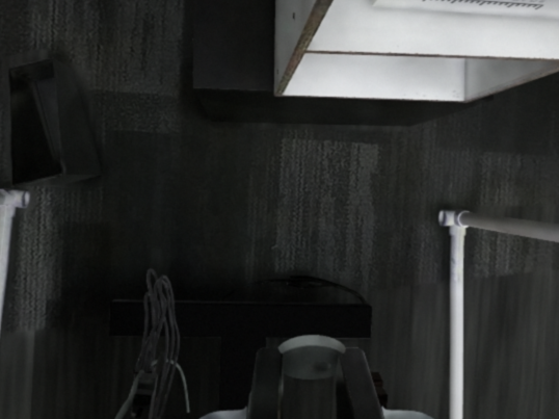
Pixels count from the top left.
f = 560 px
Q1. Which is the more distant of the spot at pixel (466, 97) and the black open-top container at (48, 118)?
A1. The black open-top container at (48, 118)

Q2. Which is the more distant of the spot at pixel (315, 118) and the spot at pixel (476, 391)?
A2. The spot at pixel (476, 391)

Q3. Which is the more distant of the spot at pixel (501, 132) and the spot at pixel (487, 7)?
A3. The spot at pixel (501, 132)

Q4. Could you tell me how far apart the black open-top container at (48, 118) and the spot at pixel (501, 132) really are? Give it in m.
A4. 1.10 m

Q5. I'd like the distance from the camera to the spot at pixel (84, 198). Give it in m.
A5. 1.33 m

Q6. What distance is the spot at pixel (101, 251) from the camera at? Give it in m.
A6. 1.34 m

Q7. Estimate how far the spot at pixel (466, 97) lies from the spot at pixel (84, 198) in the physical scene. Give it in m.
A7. 0.89 m

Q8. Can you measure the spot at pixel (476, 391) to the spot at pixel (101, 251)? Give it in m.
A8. 0.99 m

